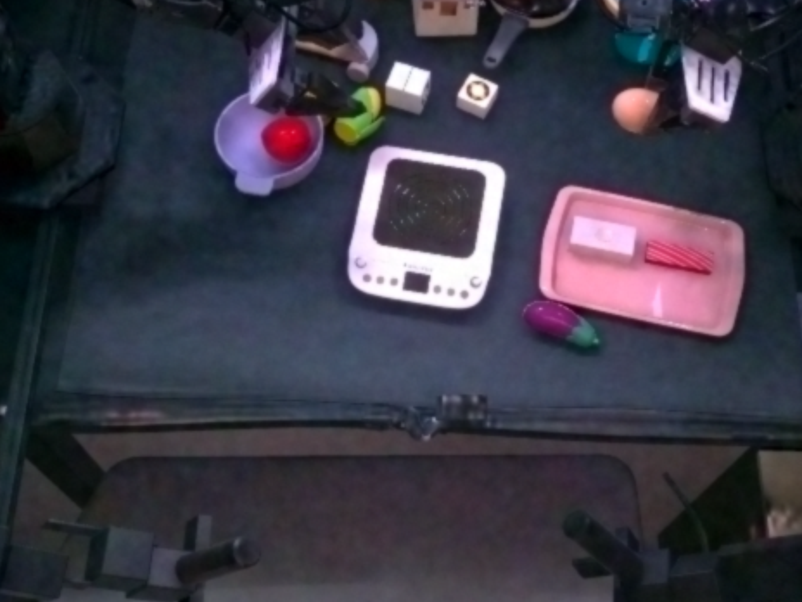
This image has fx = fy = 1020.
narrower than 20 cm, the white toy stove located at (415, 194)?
yes
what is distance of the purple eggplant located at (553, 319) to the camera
approx. 109.1 cm
